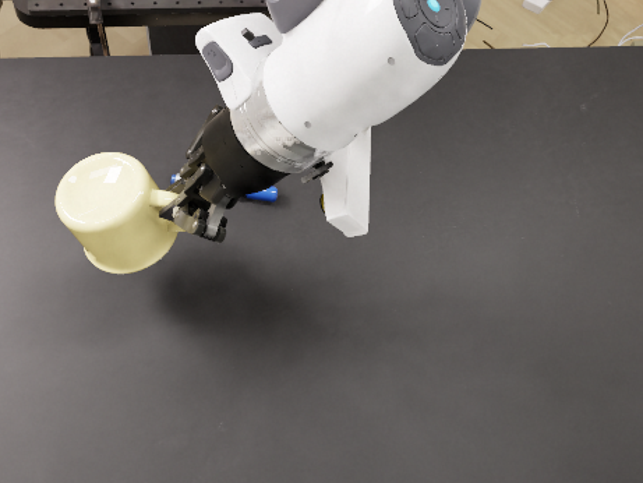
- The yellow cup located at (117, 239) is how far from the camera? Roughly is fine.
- 26 in
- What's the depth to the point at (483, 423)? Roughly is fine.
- 31 in
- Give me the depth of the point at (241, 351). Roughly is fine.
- 31 in
